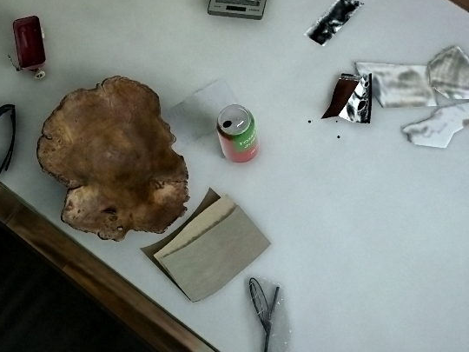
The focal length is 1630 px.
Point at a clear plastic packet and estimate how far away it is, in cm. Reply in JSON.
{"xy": [271, 328], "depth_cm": 271.8}
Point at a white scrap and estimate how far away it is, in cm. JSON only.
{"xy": [459, 117], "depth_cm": 282.9}
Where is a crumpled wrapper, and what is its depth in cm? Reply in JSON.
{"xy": [346, 95], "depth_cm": 286.0}
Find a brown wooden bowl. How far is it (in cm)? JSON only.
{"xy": [115, 135], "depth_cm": 288.6}
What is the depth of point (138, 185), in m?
2.835
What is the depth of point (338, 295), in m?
2.734
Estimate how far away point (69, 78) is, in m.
2.960
